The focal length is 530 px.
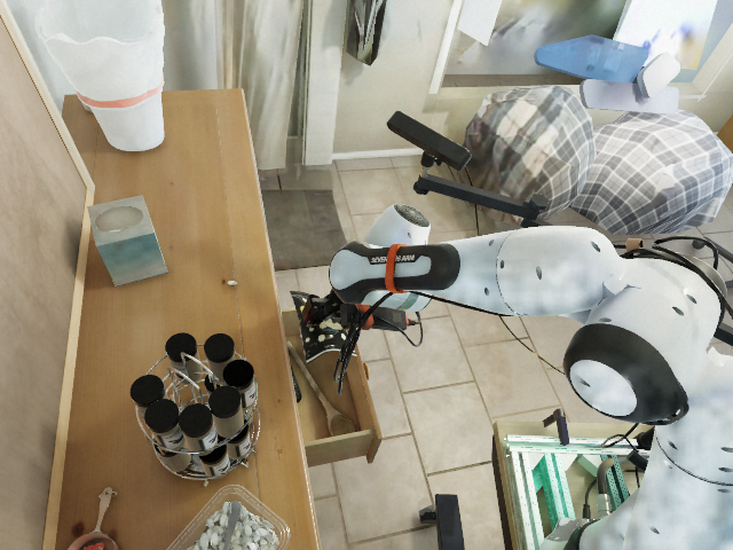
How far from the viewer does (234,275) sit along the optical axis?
3.793ft

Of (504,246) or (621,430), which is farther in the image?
(621,430)

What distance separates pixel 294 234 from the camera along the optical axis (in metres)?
2.404

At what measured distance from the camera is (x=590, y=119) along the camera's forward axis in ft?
7.362

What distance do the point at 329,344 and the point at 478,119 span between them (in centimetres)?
158.0

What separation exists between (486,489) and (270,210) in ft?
4.954

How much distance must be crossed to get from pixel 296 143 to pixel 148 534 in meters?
2.072

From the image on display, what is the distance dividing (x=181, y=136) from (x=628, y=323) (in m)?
1.245

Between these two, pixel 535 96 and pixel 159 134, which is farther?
pixel 535 96

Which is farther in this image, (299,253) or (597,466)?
(299,253)

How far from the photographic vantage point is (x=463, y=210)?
2667 millimetres

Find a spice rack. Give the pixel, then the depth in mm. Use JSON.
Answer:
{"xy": [192, 465], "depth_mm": 888}

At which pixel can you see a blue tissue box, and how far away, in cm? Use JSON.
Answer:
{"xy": [120, 249], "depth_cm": 103.1}

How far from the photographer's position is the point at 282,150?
2584mm

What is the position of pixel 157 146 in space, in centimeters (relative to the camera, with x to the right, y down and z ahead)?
(-54.9, -33.8, 138.1)

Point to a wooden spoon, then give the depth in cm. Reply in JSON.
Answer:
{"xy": [337, 422], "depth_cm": 123.1}

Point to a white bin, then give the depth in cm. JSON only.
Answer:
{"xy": [121, 61], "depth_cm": 110.0}

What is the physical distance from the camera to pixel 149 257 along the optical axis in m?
1.080

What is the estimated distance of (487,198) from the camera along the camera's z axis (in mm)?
1040

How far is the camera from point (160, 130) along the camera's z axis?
134.3 centimetres

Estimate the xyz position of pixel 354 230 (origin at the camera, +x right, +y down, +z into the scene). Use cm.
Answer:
(-5.7, -20.7, 247.4)
